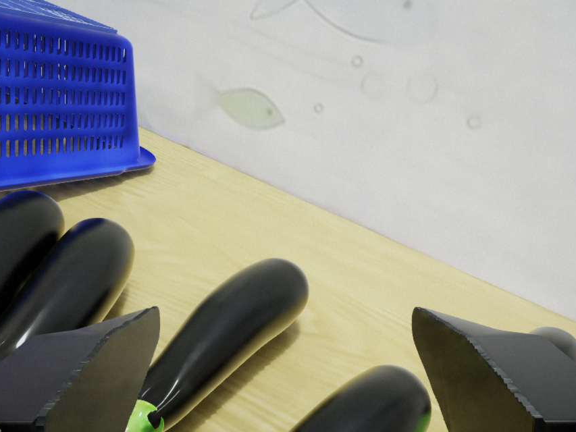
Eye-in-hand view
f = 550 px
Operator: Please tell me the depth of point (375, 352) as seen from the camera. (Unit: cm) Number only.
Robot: 34.0
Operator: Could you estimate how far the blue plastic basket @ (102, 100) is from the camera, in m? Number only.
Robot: 0.434
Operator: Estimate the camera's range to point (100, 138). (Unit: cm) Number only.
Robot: 43.9
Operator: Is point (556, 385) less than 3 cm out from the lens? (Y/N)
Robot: N
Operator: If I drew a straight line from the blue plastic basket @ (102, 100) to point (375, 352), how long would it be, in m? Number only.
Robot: 0.281
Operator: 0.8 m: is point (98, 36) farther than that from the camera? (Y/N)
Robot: N
